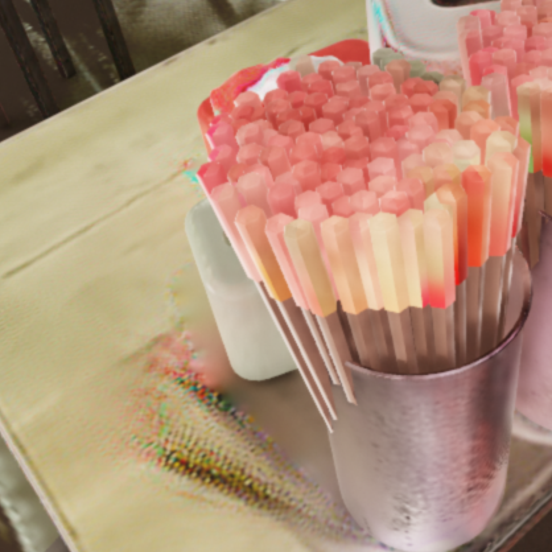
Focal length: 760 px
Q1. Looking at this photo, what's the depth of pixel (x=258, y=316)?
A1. 17.2 inches

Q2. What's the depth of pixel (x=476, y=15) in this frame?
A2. 12.5 inches

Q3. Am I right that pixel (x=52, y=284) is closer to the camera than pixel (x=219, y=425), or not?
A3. no

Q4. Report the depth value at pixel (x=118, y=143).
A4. 27.0 inches

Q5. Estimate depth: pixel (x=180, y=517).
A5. 16.8 inches

